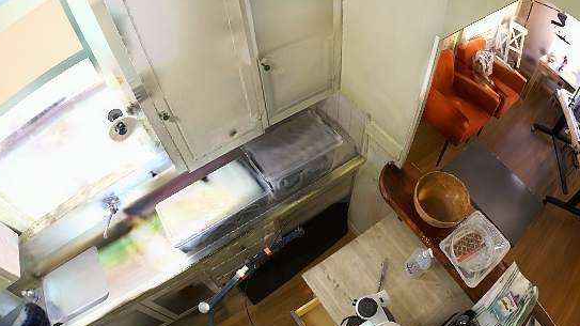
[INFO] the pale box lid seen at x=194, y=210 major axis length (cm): 57
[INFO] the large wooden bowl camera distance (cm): 132
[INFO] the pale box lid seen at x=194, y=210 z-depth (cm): 151
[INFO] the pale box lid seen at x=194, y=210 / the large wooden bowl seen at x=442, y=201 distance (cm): 124
